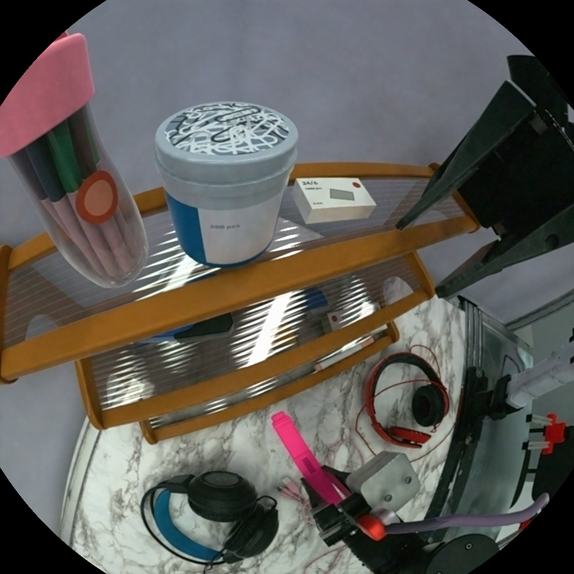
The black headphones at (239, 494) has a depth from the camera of 21.9 centimetres.
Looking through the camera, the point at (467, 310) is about 55.0 centimetres away.
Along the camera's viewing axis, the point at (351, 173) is 18.9 centimetres out.
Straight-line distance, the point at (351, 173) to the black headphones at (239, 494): 39.7 centimetres.
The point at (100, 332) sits 9.4 centimetres from the camera.
